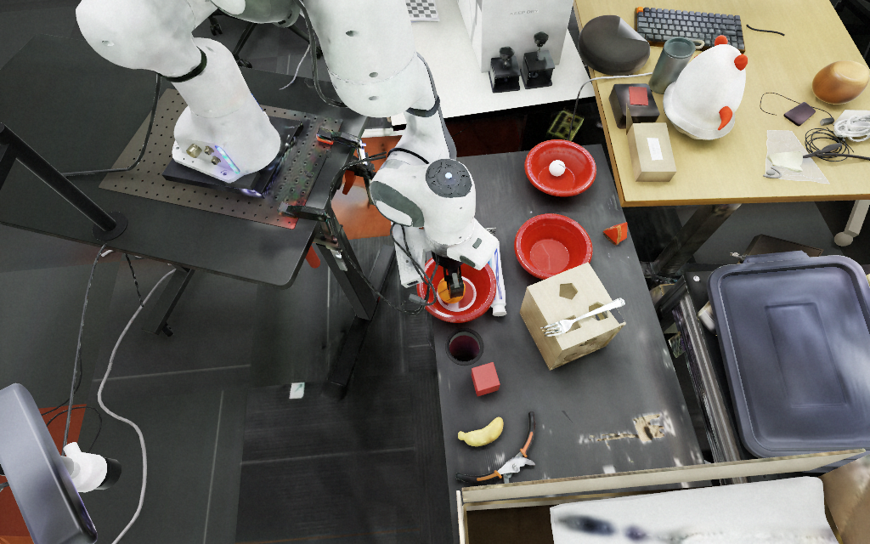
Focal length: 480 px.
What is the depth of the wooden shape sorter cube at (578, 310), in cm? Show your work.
Real size ≈ 18.5 cm
Edge pixels: (531, 334), (609, 295)
Size in pixels = √((609 - 531)² + (334 - 295)²) = 87 px
Distance = focal length × real size / size in pixels = 480 × 18.5 / 87 = 102.1 cm
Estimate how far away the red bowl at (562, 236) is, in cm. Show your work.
Real size ≈ 17.6 cm
Edge pixels: (516, 256), (585, 231)
Size in pixels = √((585 - 516)² + (256 - 231)²) = 73 px
Distance = focal length × real size / size in pixels = 480 × 17.6 / 73 = 115.7 cm
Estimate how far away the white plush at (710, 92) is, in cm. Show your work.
Real size ≈ 16.5 cm
Edge pixels: (684, 68), (734, 114)
Size in pixels = √((734 - 684)² + (114 - 68)²) = 68 px
Distance = focal length × real size / size in pixels = 480 × 16.5 / 68 = 116.5 cm
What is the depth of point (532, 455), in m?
0.94
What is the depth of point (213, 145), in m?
0.91
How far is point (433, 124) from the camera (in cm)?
75.8
